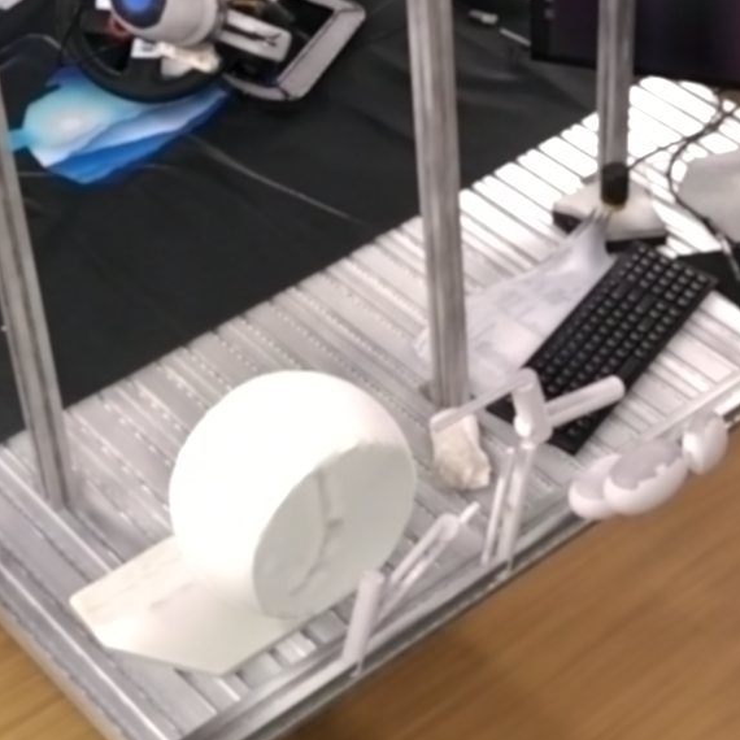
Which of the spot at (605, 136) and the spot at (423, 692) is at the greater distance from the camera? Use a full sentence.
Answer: For the spot at (605, 136) versus the spot at (423, 692), the deeper object is the spot at (423, 692).
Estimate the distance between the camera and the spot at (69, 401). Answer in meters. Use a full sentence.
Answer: The spot at (69, 401) has a depth from the camera of 2.26 m.
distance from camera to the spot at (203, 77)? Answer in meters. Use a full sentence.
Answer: The estimated depth of the spot at (203, 77) from the camera is 2.55 m.
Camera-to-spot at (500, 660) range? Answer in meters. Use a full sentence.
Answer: The spot at (500, 660) sits 2.88 m from the camera.
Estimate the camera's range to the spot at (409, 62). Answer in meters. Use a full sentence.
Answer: From the look of it, the spot at (409, 62) is 2.73 m from the camera.
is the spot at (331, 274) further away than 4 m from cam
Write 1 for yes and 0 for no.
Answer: 0
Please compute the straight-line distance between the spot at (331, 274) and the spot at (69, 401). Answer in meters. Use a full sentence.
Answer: The real-world distance between the spot at (331, 274) and the spot at (69, 401) is approximately 0.36 m.
